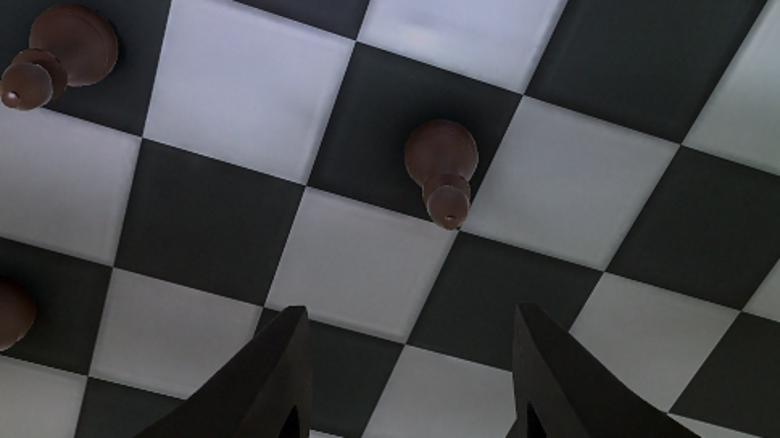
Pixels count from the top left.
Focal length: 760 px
The point at column 709, row 99, relative to the gripper: left side or right side?
Answer:
right
The point at column 53, row 276, relative to the gripper: left side or right side?
Answer:
left
remaining gripper advance to the point at column 709, row 99 in cm?
Answer:
5.6
gripper pushed 10 cm where it points... still short of the point at column 53, row 276? True or false?
Answer:
false
From the gripper's perspective, how far above or below its aim is the point at column 709, row 99 in cm? Use signs: + is up.
Answer:
1.5
